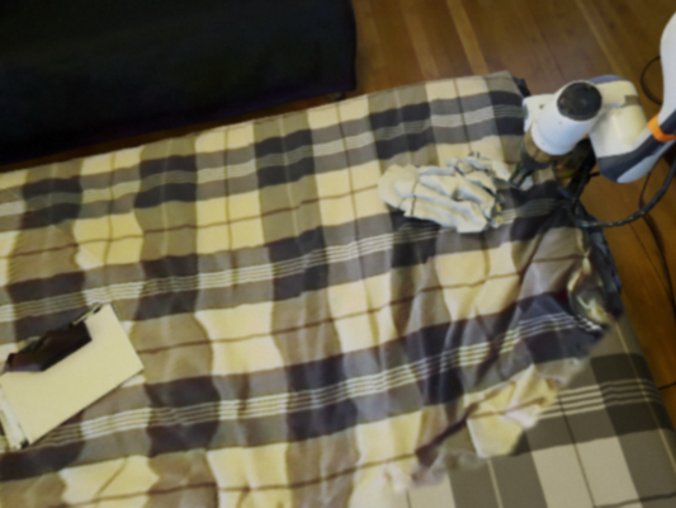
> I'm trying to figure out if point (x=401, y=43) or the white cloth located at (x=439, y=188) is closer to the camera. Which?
It's the white cloth located at (x=439, y=188).
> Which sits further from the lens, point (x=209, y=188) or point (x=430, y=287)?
Point (x=209, y=188) is deeper.
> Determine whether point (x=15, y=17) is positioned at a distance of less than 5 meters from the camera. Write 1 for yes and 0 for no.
1
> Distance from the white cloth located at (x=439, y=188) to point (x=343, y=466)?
0.60 meters or so.
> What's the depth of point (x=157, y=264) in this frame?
1.59 meters or so.
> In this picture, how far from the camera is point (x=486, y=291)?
About 1.43 meters.
